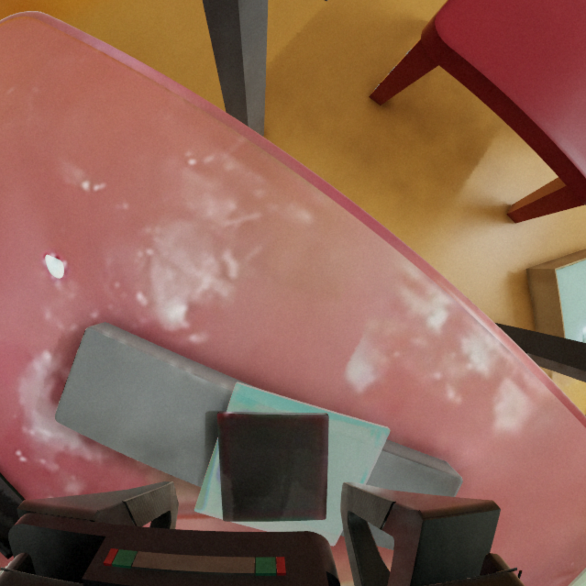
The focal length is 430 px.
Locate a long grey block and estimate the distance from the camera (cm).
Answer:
(168, 421), 18.2 cm

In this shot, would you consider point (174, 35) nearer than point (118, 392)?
No

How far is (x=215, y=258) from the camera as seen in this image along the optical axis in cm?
20.3

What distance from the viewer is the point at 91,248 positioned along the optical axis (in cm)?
19.8

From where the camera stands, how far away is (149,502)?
0.11 meters

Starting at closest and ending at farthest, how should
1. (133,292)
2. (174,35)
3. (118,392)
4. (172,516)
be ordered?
(172,516) → (118,392) → (133,292) → (174,35)

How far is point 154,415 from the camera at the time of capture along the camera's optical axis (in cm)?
18.1

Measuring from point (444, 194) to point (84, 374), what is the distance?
75.7 centimetres

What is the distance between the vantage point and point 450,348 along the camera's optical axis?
0.705ft

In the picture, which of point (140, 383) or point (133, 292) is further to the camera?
point (133, 292)

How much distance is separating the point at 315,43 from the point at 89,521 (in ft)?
2.87

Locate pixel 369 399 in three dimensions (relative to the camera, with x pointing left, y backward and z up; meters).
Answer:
(-0.039, -0.212, -0.054)

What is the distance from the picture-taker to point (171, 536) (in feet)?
0.24

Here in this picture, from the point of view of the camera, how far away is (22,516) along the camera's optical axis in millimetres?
72

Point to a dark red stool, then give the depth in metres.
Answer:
[553,33], 0.469 metres

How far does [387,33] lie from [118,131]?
2.565ft

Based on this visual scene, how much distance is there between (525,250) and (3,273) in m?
0.89

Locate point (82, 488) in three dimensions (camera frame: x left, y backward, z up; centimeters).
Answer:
(11.7, -20.2, -10.9)

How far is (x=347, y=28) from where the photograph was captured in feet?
2.49
